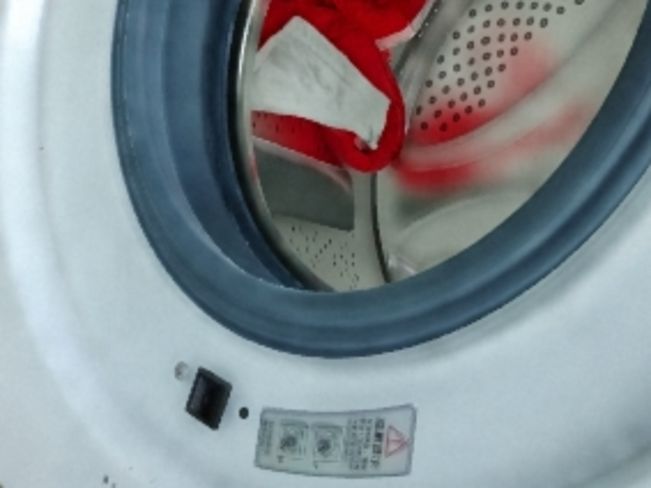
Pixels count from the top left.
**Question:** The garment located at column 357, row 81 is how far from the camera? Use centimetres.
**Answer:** 66.6

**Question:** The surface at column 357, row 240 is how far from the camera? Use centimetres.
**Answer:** 76.1

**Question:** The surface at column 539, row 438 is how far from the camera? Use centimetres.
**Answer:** 27.0

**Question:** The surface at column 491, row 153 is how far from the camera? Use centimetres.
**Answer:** 69.0

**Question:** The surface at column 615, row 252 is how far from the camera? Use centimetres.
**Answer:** 26.0

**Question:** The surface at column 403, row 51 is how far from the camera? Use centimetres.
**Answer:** 79.1

